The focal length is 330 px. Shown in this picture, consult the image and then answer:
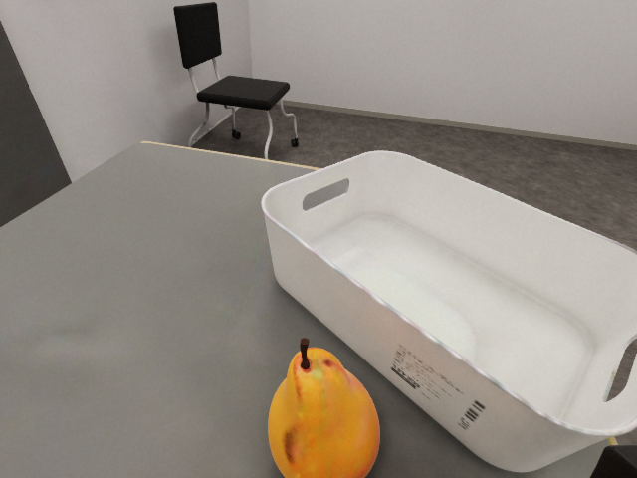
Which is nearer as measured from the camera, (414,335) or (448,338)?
(414,335)

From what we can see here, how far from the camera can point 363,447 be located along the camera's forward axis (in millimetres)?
188

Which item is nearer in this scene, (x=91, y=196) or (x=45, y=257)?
(x=45, y=257)

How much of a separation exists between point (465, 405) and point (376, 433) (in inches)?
2.28

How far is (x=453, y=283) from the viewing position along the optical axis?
0.36 m

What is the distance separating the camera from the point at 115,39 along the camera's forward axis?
1.50 metres

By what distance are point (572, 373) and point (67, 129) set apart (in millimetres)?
1698

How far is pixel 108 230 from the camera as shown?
394mm

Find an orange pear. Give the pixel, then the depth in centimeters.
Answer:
(326, 430), 17.8 centimeters

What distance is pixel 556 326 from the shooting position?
0.32 m

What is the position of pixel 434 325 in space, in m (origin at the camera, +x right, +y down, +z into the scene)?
(0.109, 0.081, 0.315)

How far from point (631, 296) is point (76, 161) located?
1.74m

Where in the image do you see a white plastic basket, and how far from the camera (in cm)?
[414,302], 33.6 cm

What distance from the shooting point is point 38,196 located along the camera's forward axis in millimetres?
1132

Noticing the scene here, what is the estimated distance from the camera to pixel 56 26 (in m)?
1.22

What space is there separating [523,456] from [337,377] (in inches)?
4.93

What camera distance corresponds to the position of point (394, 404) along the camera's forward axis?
0.838ft

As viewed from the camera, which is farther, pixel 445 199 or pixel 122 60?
pixel 122 60

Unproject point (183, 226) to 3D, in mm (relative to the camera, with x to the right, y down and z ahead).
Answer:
(-165, -15, 410)

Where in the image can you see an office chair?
(231, 93)
